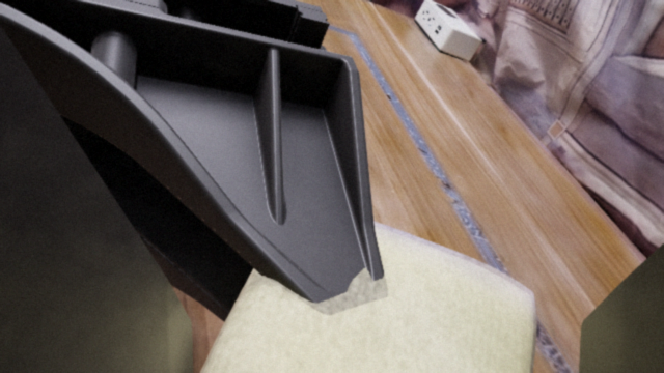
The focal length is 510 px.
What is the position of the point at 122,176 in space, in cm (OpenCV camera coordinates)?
(-5.9, -0.3, 14.4)

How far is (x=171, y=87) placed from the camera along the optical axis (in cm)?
13.3

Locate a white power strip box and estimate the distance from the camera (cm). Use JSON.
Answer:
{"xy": [458, 33], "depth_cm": 89.9}

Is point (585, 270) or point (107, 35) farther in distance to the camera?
point (585, 270)

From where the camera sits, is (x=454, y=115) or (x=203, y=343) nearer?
(x=203, y=343)

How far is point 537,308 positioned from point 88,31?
1.345ft

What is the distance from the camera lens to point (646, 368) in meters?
0.077

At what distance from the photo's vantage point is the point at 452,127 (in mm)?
663

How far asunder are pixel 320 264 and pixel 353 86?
0.052 m

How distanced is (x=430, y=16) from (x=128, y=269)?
97.9 cm

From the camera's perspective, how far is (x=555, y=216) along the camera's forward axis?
586 mm

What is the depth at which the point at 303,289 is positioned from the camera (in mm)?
106

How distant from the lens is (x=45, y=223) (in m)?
0.051

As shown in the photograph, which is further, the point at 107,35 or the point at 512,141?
the point at 512,141

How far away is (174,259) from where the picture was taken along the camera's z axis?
0.421 feet

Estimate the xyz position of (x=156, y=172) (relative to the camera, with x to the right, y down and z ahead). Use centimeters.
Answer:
(-4.0, -0.3, 11.6)

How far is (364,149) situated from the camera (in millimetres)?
131

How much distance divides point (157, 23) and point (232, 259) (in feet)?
0.204
